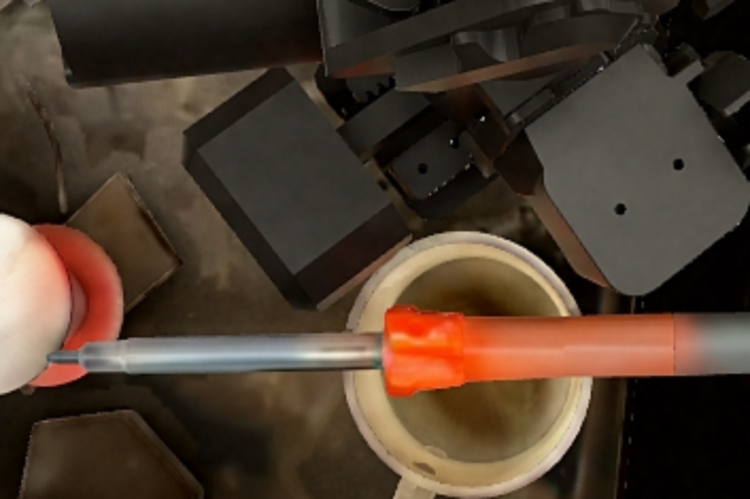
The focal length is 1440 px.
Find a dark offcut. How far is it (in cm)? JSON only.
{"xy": [128, 487], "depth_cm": 49.5}
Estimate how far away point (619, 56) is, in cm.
37.6
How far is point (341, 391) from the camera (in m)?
0.513
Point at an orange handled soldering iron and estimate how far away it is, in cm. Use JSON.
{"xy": [440, 357], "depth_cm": 41.1}
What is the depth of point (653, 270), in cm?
38.6
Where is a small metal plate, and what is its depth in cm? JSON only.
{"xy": [134, 241], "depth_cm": 50.7}
